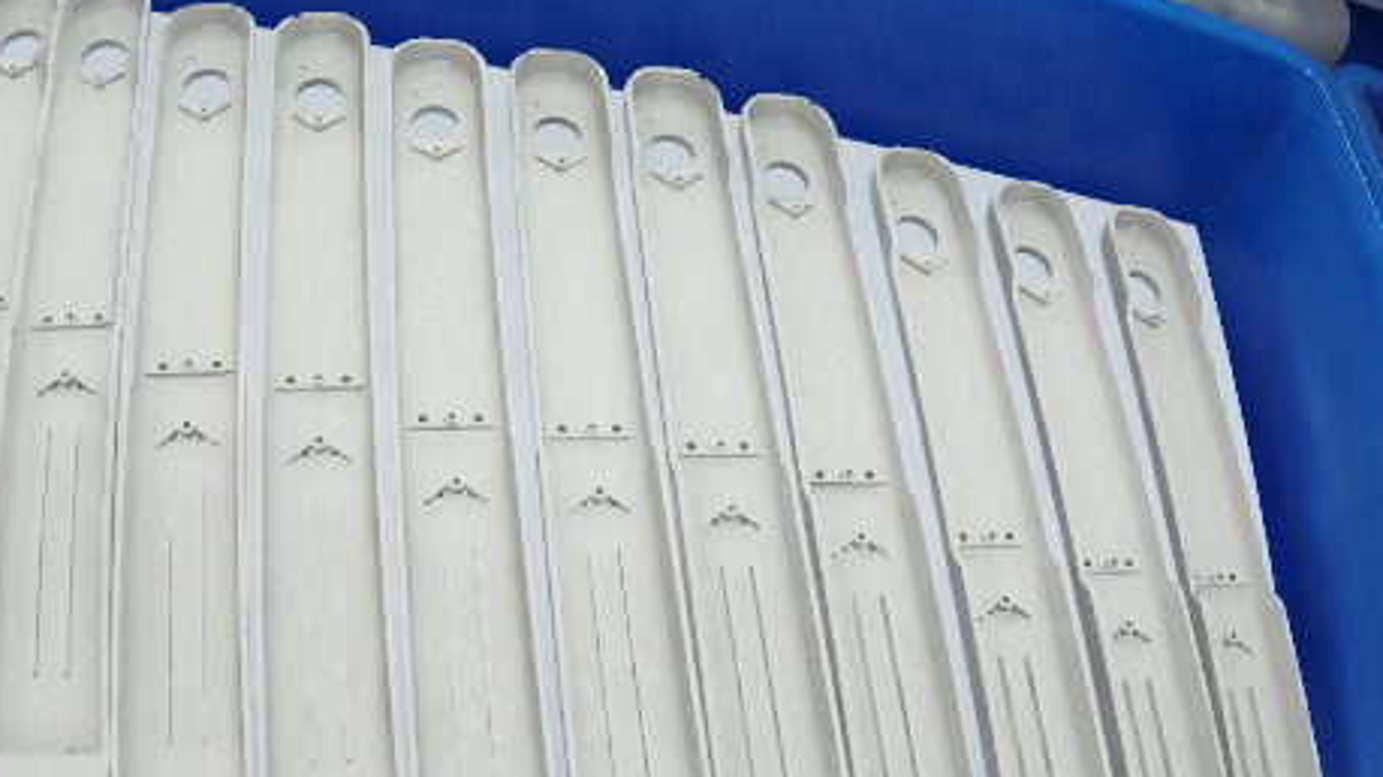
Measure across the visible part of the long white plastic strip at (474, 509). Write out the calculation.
Physical span ≈ 2.8 cm
Endpoints: (395, 517), (527, 504)
Span in pixels = sqrt((527 - 395)^2 + (517 - 504)^2) = 133 px
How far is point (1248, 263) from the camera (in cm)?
33.4
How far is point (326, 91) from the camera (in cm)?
33.5
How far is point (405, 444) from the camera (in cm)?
27.0
